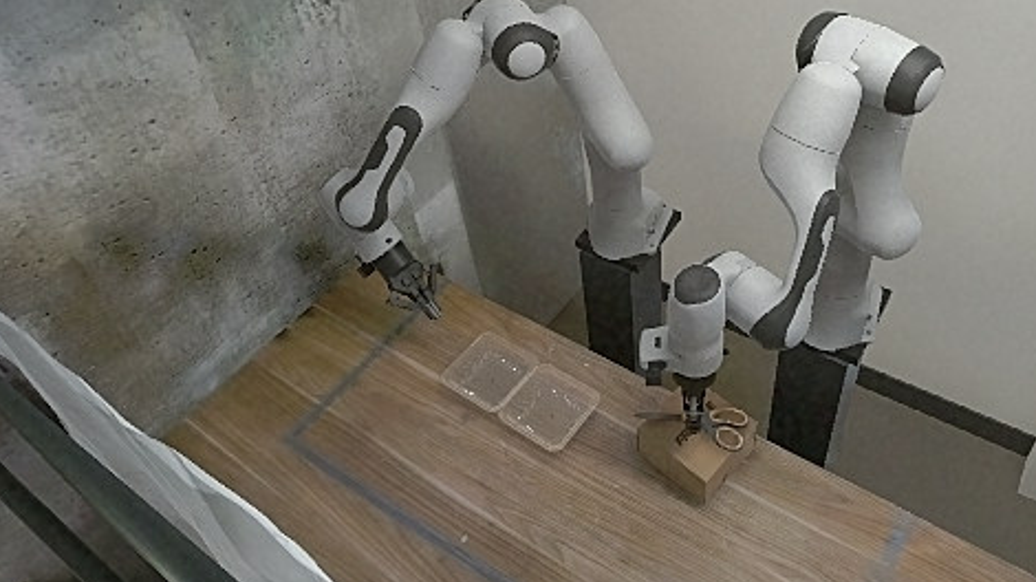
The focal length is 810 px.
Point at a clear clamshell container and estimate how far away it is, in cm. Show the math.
Position in the image: (569, 406)
Opposite edges: (463, 351), (579, 425)
Apparent size = sqrt((579 - 463)**2 + (425 - 351)**2) = 138 px
Actual size ~ 28.6 cm
Distance = focal length * actual size / apparent size = 810 * 28.6 / 138 = 167.9 cm
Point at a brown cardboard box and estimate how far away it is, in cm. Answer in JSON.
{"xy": [693, 459], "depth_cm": 138.6}
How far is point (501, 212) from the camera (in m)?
2.368
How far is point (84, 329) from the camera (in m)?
1.397
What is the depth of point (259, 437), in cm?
158.9
